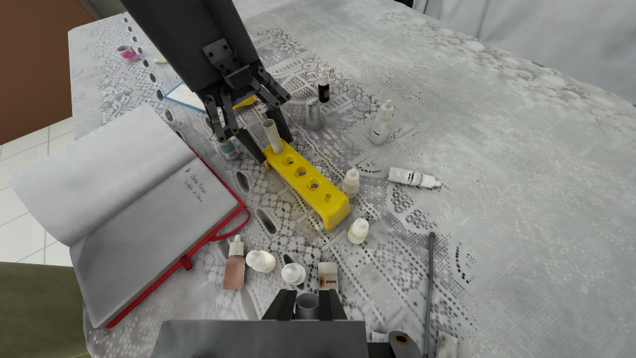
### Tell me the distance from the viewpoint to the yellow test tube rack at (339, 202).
24.7 cm from the camera.

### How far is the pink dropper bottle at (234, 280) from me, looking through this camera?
Roughly 23.5 cm from the viewpoint.

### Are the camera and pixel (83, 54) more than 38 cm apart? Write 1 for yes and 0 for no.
1

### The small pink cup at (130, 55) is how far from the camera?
52.5 cm.

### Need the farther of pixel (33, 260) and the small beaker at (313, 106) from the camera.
Pixel (33, 260), it's more distant.

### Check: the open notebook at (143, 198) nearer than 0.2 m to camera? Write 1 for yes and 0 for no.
0

